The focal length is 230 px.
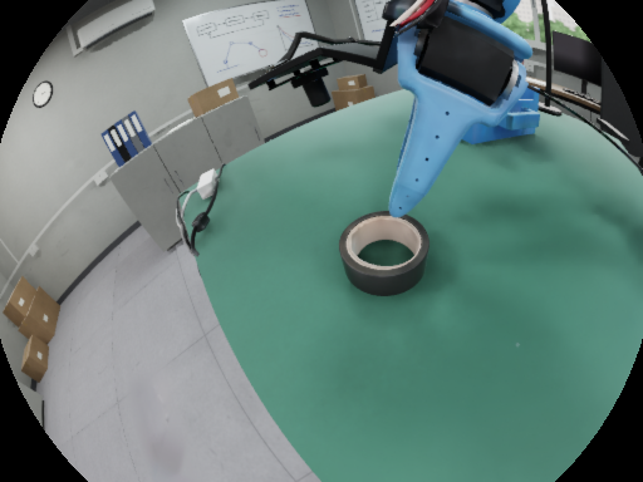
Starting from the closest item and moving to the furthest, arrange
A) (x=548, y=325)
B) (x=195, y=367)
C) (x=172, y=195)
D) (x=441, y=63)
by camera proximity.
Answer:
(x=441, y=63), (x=548, y=325), (x=195, y=367), (x=172, y=195)

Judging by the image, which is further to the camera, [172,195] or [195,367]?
[172,195]

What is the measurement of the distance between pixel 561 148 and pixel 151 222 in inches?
80.81

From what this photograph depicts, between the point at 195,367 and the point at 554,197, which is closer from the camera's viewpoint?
the point at 554,197

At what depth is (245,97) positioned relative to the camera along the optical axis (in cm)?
147.7

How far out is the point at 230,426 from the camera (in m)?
0.65

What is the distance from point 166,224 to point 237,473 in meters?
1.67

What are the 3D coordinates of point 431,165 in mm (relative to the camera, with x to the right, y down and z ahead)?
(42, -29, 79)

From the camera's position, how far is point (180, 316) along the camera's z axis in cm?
111.6

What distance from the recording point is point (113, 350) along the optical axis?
1.00m

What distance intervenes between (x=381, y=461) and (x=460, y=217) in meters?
0.16

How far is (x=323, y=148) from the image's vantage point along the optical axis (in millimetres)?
299

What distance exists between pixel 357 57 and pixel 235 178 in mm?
271

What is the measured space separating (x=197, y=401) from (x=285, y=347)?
1042mm

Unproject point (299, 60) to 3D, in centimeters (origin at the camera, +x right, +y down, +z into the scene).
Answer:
(-0.9, -7.7, 7.8)

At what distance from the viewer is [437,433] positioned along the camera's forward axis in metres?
0.07

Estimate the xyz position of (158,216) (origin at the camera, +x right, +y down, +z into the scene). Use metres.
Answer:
(-1.231, -0.185, 1.446)

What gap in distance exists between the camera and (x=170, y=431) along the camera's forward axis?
63.0 centimetres

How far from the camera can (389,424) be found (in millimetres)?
75

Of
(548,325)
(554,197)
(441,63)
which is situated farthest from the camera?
(554,197)

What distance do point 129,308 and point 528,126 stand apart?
2.12 metres

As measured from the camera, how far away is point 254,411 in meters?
0.69

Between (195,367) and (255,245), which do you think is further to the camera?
(195,367)
